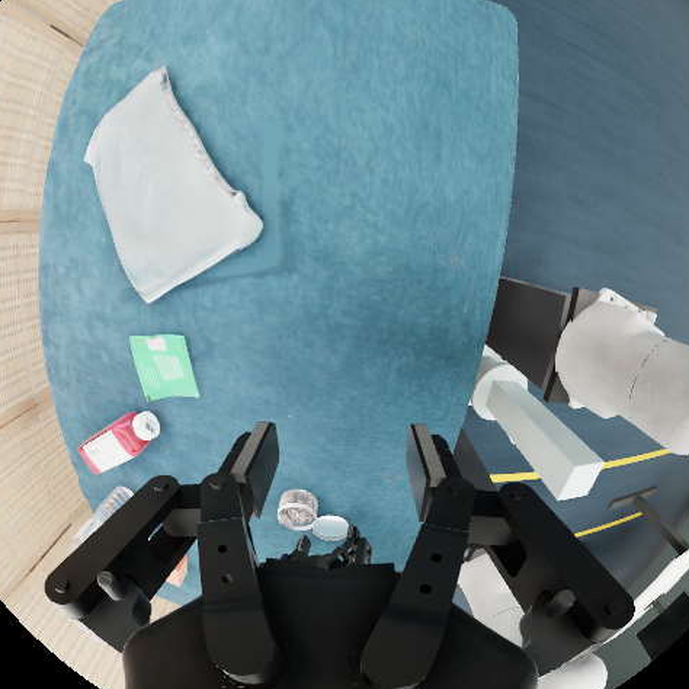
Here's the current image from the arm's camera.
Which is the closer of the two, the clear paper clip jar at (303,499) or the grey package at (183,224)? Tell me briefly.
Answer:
That would be the grey package.
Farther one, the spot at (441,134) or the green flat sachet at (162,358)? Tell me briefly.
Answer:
The green flat sachet at (162,358) lies farther out.
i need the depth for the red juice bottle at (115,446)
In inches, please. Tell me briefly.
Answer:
Approximately 15.3in.
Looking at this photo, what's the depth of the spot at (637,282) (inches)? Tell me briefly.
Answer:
The depth is 41.6in.
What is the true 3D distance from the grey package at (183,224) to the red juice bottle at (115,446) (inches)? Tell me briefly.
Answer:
About 13.6in apart.
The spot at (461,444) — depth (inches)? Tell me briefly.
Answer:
It's 35.2in away.
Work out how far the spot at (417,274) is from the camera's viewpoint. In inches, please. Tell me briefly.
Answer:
14.2in, roughly.
